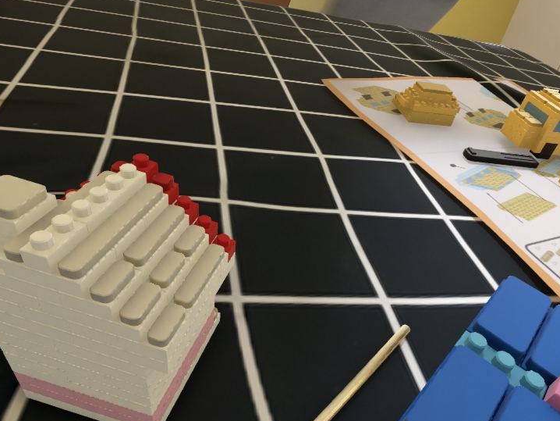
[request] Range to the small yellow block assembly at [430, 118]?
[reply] 225 millimeters
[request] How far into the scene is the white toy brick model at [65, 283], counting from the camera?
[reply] 57 millimeters
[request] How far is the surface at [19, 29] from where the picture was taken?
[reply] 250 millimeters
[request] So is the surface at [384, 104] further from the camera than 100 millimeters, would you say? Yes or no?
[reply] yes
